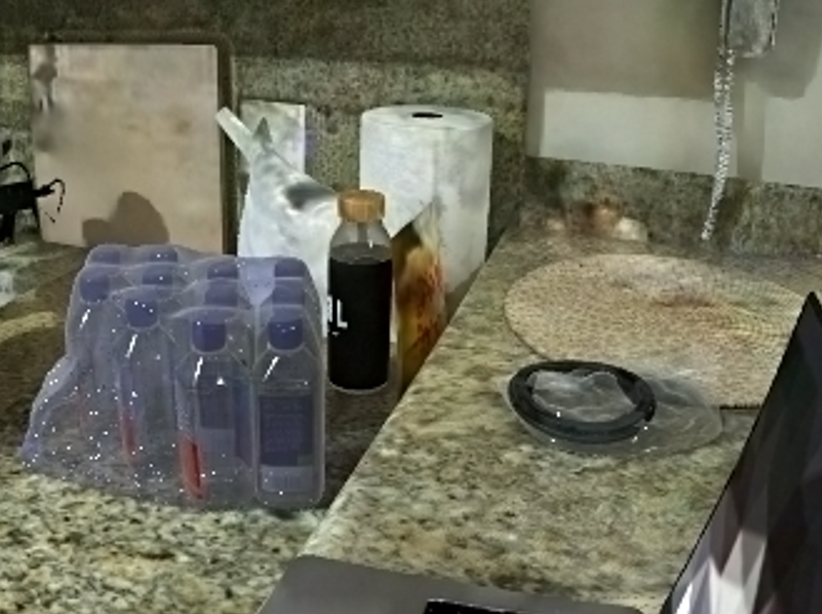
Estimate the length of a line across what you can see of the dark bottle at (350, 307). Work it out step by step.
Actual size ≈ 7.1 cm
Edges: (327, 307), (392, 307)
Apparent size = 392 − 327 = 65 px
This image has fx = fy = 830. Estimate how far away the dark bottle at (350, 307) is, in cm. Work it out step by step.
Distance from the camera = focal length × actual size ÷ apparent size = 830 × 7.1 ÷ 65 = 90.7 cm
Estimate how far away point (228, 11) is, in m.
1.21
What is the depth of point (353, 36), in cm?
114.1
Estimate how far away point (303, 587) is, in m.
0.45
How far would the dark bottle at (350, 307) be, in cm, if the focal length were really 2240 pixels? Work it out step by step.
Distance from the camera = focal length × actual size ÷ apparent size = 2240 × 7.1 ÷ 65 = 244.7 cm
